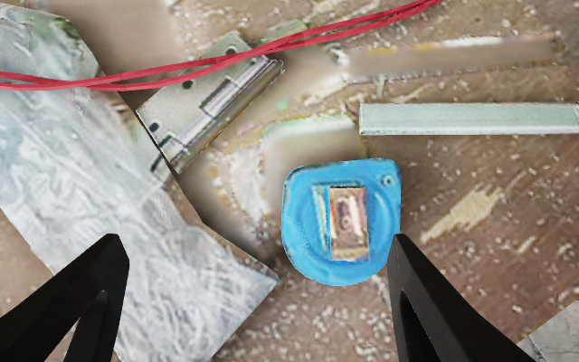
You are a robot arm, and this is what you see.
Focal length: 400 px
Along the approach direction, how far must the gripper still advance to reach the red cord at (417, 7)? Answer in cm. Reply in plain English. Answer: 14.4 cm more.
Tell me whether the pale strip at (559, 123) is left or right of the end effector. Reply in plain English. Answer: For the pale strip at (559, 123), it's right.
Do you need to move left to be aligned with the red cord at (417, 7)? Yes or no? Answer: No
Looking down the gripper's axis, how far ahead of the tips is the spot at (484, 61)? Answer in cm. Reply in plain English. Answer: I'd say 12.8 cm.
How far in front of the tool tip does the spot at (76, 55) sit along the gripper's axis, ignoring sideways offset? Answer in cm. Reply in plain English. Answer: 11.7 cm ahead.
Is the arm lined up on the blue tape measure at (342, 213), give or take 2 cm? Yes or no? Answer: No
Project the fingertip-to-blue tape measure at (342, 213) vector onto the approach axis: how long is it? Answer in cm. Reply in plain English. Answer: The blue tape measure at (342, 213): 4.5 cm.
